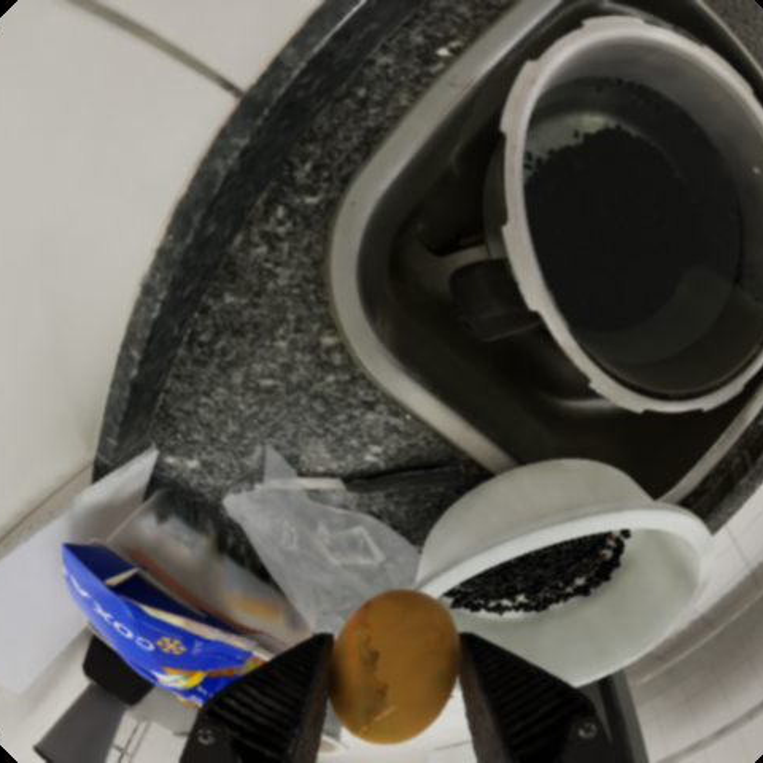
Relative to the gripper, how far over to the left or right is the translucent white plastic tub located at (x=199, y=566)?
Answer:
Left 6.5 inches
Relative to the gripper, how far over to the left or right is the black handled knife located at (x=380, y=477)?
Answer:
Left 0.3 inches
Relative to the gripper, how far over to the left or right is the white cutting board located at (x=32, y=566)?
Answer:
Left 10.6 inches
Relative to the gripper, how far over to the left or right is the large round pot located at (x=600, y=247)?
Answer:
Right 7.2 inches
